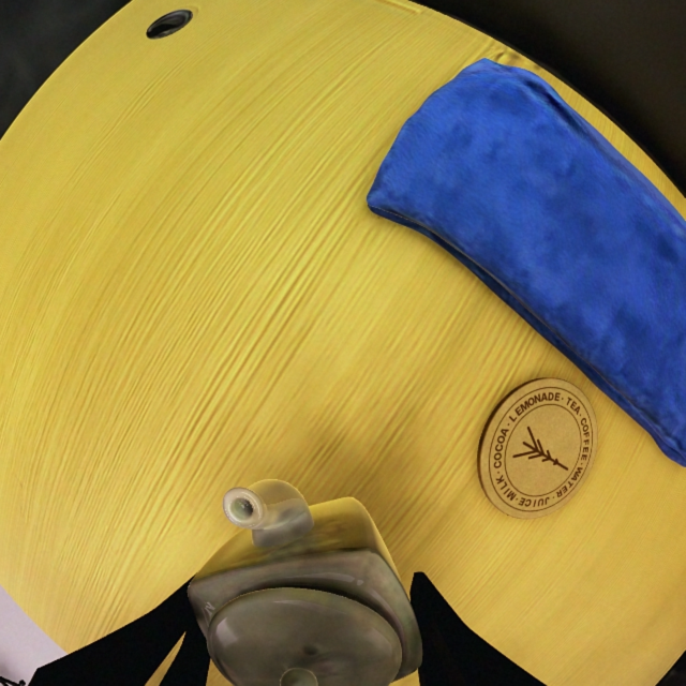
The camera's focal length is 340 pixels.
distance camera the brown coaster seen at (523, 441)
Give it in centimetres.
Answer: 18.8 centimetres
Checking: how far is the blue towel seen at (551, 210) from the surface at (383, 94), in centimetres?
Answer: 14.9 centimetres
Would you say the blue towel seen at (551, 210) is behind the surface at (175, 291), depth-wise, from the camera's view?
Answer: No
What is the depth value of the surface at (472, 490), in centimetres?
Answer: 19.2 centimetres
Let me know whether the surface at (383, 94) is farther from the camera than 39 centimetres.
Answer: No
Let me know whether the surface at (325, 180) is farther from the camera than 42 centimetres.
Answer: No
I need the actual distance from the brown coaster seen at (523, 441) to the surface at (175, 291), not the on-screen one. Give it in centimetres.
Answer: 23.9 centimetres
